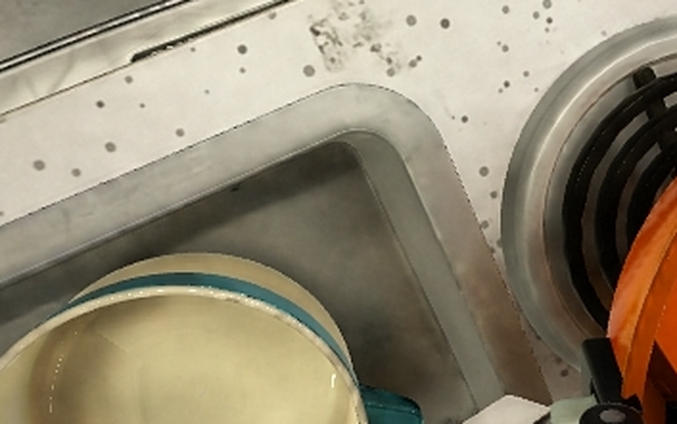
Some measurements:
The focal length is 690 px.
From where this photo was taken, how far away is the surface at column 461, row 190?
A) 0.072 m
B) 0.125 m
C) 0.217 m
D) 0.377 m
C
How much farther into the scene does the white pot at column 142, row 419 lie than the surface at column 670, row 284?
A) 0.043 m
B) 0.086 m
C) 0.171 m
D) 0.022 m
C
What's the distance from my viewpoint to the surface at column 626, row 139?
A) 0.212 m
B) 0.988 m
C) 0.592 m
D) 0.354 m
A
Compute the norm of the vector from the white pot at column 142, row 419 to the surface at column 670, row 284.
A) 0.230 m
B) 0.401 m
A
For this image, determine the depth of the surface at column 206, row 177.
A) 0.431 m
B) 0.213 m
B
